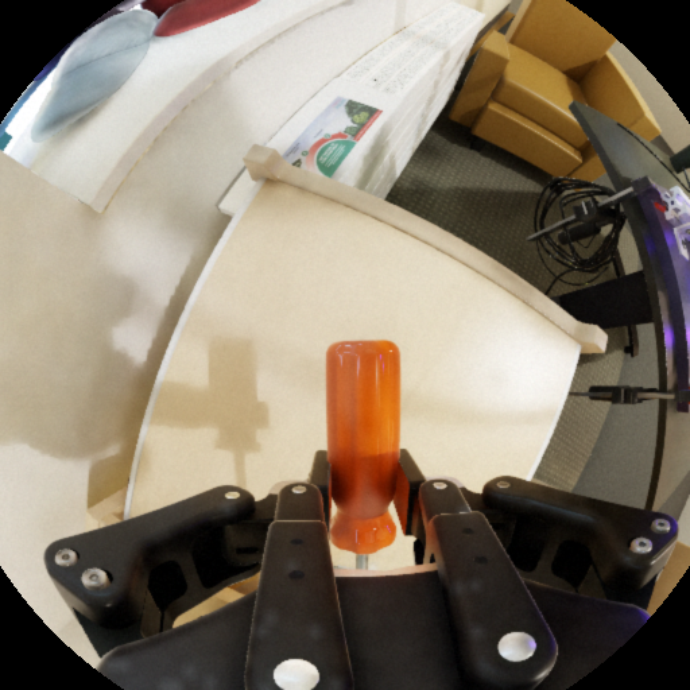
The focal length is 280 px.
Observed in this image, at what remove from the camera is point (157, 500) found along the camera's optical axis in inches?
7.71

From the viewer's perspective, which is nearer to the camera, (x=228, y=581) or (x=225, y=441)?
(x=228, y=581)

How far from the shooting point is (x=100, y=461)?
0.898 feet

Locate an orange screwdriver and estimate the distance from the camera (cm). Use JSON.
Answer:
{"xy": [356, 464], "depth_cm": 9.1}

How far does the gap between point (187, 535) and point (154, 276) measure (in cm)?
31.0

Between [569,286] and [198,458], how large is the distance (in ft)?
4.565

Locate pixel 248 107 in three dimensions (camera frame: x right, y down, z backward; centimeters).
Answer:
(-11.1, -27.4, -23.0)

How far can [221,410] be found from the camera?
202 mm

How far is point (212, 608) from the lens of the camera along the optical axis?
0.157 m

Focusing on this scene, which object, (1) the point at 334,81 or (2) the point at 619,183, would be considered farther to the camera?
(1) the point at 334,81

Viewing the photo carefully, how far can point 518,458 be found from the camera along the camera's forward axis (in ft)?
0.684

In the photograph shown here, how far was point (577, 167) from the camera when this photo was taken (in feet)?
2.388

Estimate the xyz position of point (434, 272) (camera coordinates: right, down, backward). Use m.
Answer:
(0.071, -0.057, -0.212)

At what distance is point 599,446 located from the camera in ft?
3.035

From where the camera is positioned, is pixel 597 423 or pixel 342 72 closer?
pixel 342 72

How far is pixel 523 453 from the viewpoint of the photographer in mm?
209

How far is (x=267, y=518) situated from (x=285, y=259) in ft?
0.609

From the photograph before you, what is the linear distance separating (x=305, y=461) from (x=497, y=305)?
20.2 cm
